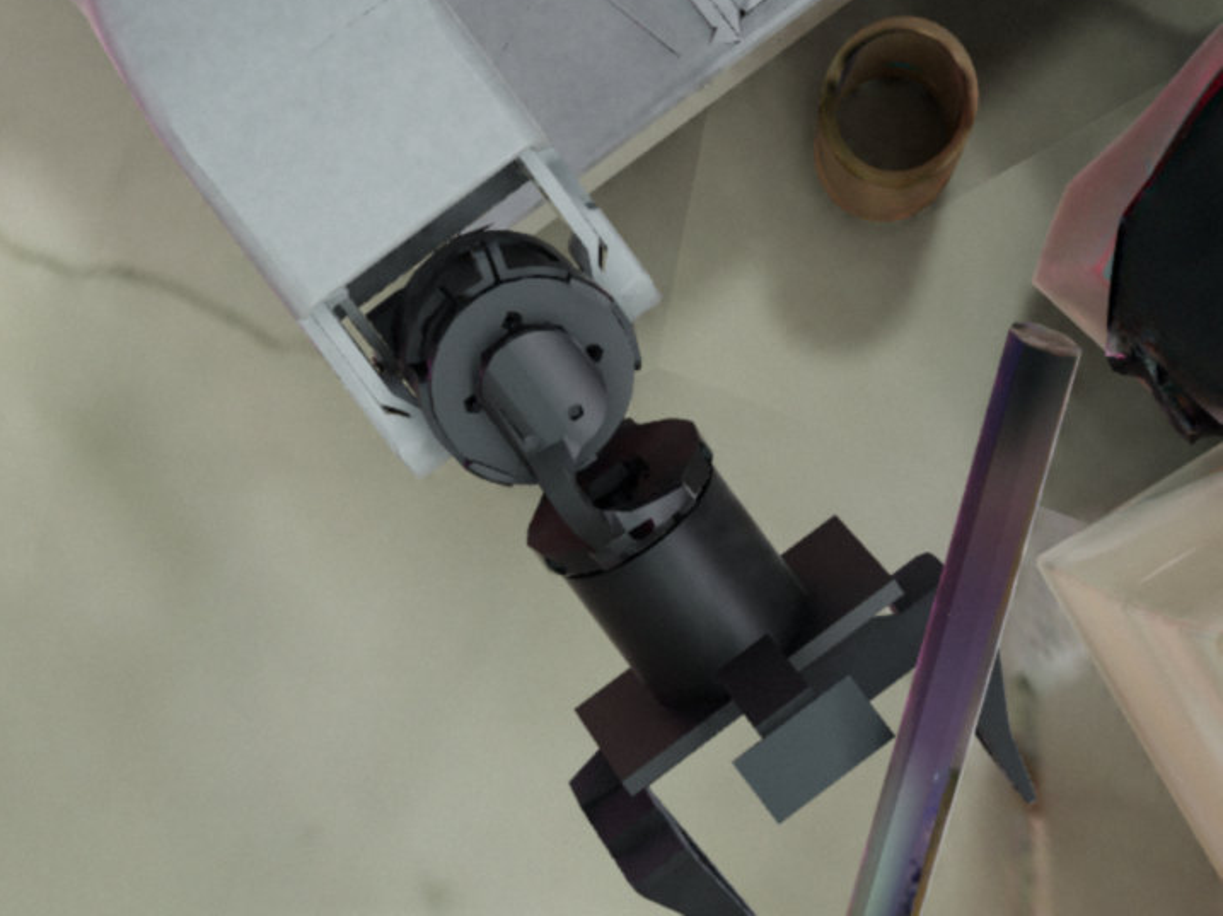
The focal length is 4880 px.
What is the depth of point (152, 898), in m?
2.445
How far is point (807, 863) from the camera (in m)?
2.434
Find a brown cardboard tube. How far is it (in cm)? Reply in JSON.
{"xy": [858, 185], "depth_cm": 232.8}
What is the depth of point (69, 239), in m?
2.463
